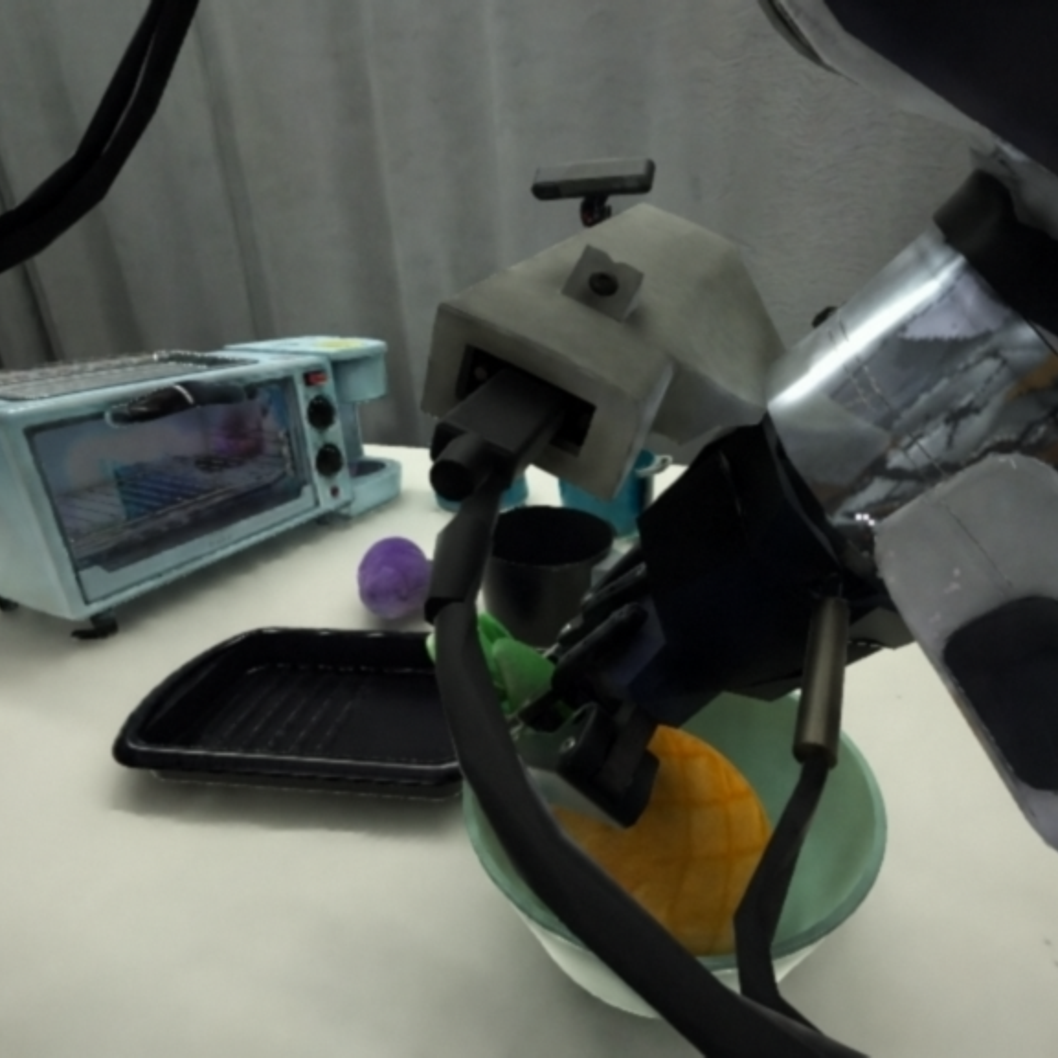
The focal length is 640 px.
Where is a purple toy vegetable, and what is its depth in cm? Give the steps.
Location: (384, 562)
Endpoints: (385, 617), (400, 536)
Apparent size = sqrt((400 - 385)^2 + (617 - 536)^2) = 82 px
Real size: about 7.3 cm
Depth = focal length * real size / apparent size = 640 * 7.3 / 82 = 57.0 cm
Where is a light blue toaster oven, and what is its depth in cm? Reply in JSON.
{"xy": [237, 469], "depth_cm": 64.4}
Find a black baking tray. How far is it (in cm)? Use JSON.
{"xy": [382, 695], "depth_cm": 46.5}
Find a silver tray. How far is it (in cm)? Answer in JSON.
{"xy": [11, 392], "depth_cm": 56.5}
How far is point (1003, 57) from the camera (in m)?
0.078
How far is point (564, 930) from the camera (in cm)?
20.3
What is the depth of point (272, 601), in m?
0.614
